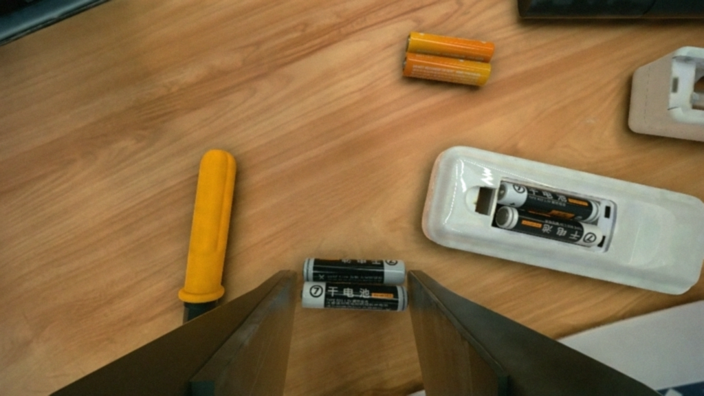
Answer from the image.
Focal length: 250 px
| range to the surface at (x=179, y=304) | 135 mm |
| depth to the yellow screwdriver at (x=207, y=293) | 118 mm |
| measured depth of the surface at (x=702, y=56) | 113 mm |
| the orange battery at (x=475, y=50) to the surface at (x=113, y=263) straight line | 219 mm |
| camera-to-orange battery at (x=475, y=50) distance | 125 mm |
